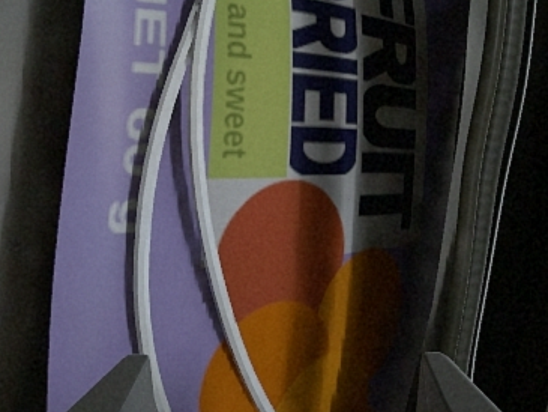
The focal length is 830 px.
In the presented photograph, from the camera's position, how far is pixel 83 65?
143 millimetres

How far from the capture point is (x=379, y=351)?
0.658ft

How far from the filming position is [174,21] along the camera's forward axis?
15.1 cm

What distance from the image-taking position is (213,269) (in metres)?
0.152

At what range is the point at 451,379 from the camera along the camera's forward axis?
0.101 m

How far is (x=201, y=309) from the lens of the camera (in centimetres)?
15.7

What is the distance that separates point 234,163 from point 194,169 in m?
0.015

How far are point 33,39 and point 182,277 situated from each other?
0.054 metres

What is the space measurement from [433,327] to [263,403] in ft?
0.124

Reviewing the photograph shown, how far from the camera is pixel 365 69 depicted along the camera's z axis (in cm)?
18.8

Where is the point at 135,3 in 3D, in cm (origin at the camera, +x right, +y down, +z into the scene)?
(-2.4, -3.6, 14.7)

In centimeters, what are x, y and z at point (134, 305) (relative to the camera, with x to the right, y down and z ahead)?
(-2.4, 1.7, 14.6)

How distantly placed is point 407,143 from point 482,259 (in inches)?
2.52

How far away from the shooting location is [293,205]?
0.171m

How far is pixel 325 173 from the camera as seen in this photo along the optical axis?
17.7 centimetres

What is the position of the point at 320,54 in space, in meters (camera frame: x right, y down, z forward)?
(0.010, -0.032, 0.176)
